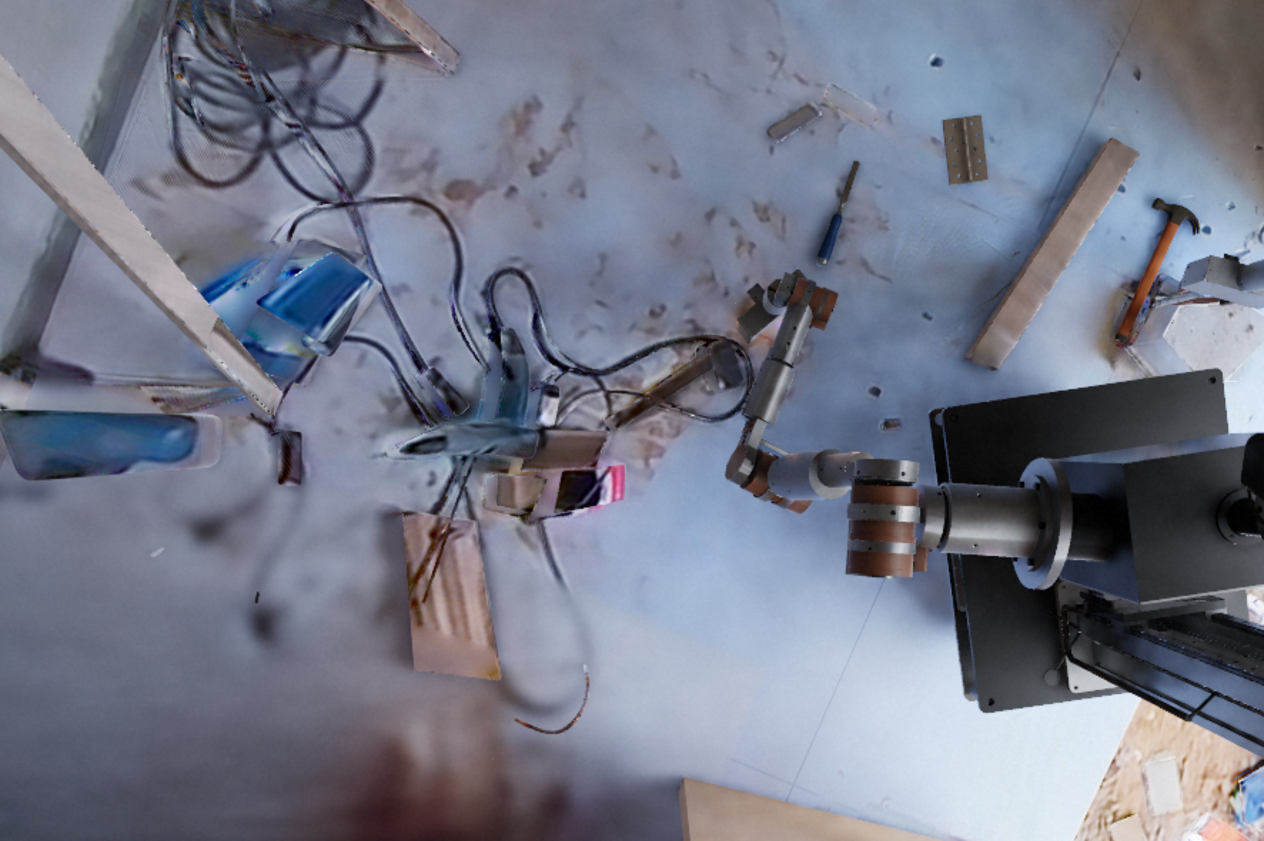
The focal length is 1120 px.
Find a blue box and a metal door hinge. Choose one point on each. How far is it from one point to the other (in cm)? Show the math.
Blue box: pixel (297, 322), depth: about 208.0 cm
Metal door hinge: pixel (962, 141), depth: about 219.0 cm
Offset in the image plane: about 132.0 cm
Depth offset = 219.0 - 208.0 = 11.0 cm
Total distance = sqrt(offset in the image plane^2 + depth offset^2) = sqrt(132.0^2 + 11.0^2) = 132.5 cm
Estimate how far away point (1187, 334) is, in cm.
208.2
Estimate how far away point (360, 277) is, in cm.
207.3
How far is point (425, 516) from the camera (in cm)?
219.8
